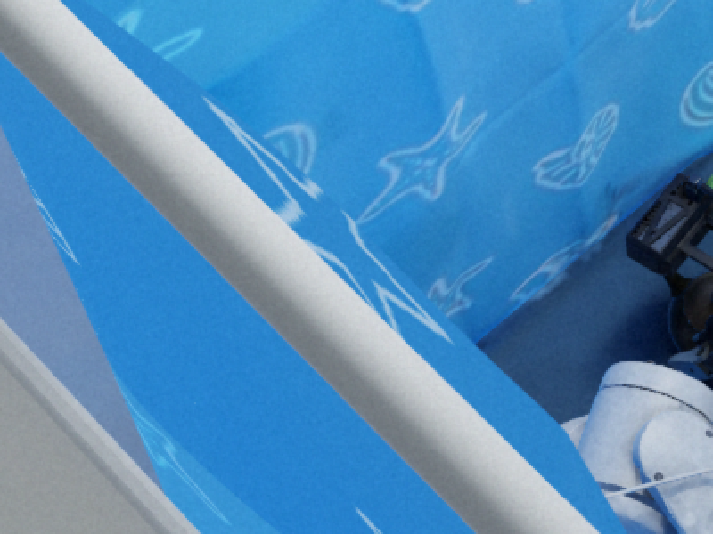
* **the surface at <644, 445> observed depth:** 1.55m
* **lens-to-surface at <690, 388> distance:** 1.59m
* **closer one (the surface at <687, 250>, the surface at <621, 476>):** the surface at <621, 476>
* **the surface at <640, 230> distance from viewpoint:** 1.88m
